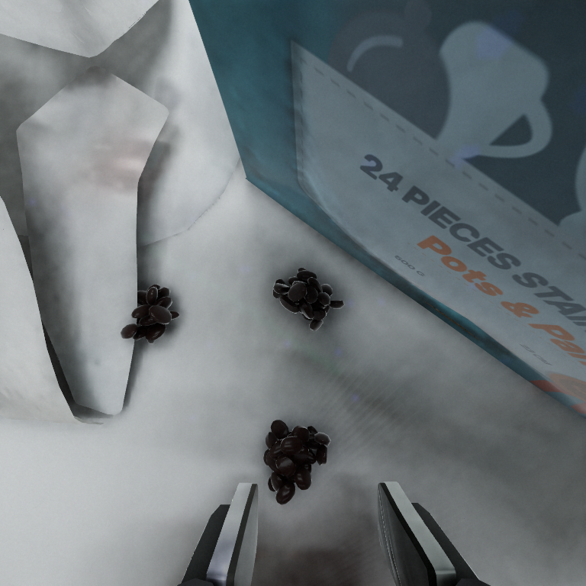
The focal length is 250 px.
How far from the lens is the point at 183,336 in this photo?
0.414 feet

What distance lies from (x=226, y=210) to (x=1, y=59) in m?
0.143

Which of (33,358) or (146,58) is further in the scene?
(146,58)

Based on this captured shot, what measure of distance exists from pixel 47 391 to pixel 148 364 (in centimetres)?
3.6

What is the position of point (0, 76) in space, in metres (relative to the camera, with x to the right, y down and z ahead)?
(-0.154, -0.113, 0.132)

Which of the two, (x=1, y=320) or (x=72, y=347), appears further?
(x=72, y=347)

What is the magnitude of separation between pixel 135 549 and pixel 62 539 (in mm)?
34

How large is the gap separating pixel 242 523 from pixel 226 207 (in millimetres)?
127

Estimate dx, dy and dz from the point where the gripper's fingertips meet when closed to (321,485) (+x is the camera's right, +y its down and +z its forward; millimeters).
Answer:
(5, 16, 29)

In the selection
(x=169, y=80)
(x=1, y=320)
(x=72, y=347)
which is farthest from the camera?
(x=169, y=80)

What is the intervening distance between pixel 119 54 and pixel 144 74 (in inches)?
0.69

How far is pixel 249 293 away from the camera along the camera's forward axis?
12.8 cm

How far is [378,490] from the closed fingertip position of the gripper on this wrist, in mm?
24

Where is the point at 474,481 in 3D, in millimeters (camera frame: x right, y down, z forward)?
(90, 93, 124)

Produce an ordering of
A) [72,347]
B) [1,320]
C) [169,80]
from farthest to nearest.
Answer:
[169,80], [72,347], [1,320]

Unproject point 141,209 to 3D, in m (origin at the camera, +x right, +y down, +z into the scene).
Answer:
(-0.077, -0.043, 0.128)

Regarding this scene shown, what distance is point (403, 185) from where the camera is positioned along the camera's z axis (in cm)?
6.4

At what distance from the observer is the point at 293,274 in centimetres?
13.0

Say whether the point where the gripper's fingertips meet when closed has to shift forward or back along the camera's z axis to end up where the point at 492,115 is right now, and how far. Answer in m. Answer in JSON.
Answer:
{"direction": "back", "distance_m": 0.054}

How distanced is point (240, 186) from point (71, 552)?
19.5 cm

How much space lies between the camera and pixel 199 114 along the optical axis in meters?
0.133

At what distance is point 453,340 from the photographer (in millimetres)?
129

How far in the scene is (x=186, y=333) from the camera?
0.414 feet

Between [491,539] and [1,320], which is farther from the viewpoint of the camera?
[491,539]

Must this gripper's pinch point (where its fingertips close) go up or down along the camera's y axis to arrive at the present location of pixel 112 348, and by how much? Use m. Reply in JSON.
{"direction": "up", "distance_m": 0.054}

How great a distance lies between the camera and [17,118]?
5.15 inches

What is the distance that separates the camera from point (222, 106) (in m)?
0.133
